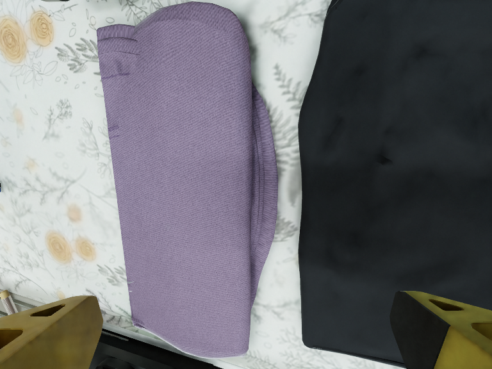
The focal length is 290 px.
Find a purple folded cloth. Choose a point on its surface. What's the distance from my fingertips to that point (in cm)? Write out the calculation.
Where the fingertips would meet: pixel (247, 306), depth ~ 9.3 cm
Purple folded cloth: pixel (177, 236), depth ~ 22.5 cm
Forward = object depth - fingertip depth = 22.5 - 9.3 = 13.2 cm
Right of the fingertips ~ -5.3 cm
Down from the fingertips ~ 0.1 cm
Total distance = sqrt(forward**2 + right**2 + down**2) = sqrt(13.2**2 + (-5.3)**2 + 0.1**2) = 14.2 cm
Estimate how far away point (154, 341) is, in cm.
29.8
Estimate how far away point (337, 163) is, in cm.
16.5
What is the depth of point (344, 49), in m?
0.148
